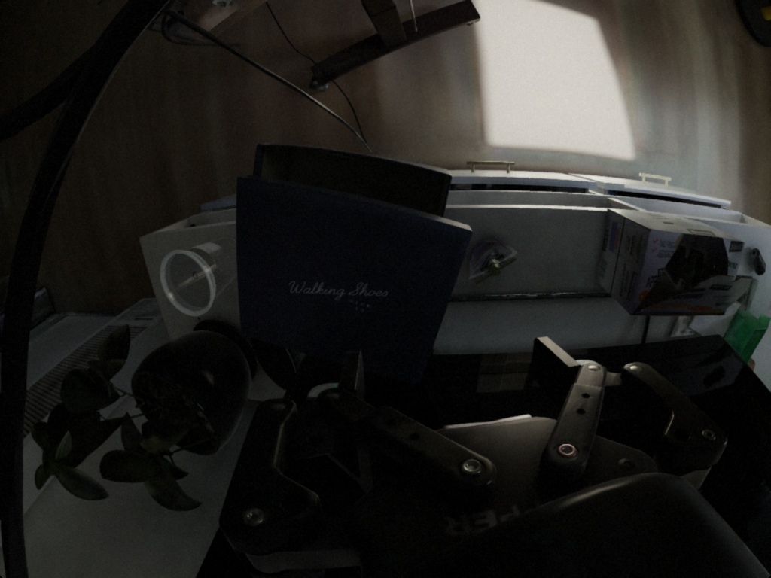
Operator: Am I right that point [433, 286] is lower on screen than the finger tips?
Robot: No.
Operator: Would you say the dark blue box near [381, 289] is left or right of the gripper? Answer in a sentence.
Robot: For alignment with the dark blue box near [381, 289], the direction of travel is left.
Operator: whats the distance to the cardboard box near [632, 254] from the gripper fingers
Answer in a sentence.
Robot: The cardboard box near [632, 254] is located 42.3cm from the end effector's fingertips.
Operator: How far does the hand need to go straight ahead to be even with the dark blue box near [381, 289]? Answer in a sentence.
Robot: Looking down the gripper's axis, the fingertips are behind the dark blue box near [381, 289] by 27.9cm.
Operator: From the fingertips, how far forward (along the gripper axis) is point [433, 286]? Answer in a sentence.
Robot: The fingertips would draw level with point [433, 286] after a forward move of 26.4cm.
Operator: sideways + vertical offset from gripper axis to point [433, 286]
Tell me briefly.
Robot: It's 3.2cm right and 2.6cm down.
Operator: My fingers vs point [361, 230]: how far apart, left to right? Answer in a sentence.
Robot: Measured sideways from the fingers, the position of point [361, 230] is 6.1cm left.
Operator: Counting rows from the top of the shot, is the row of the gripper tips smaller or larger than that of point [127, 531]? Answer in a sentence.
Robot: The row number is smaller for the gripper tips.
